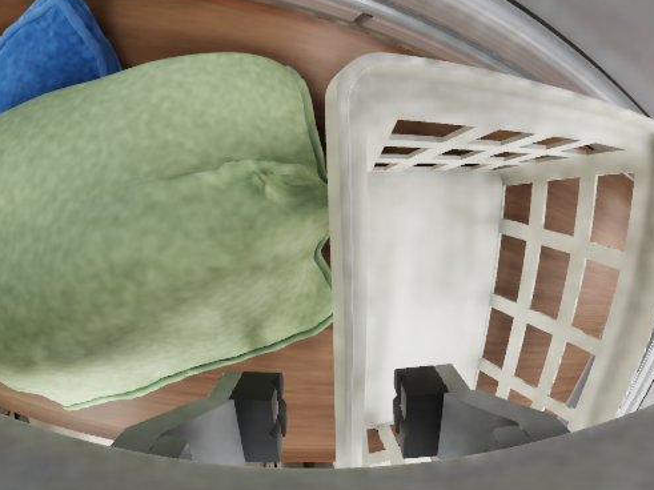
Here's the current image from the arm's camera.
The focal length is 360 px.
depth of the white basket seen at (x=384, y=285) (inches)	4.9
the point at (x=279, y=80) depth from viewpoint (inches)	3.4
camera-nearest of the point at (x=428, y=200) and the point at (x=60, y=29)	point at (x=60, y=29)
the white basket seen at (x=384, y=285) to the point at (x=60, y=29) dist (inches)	5.2
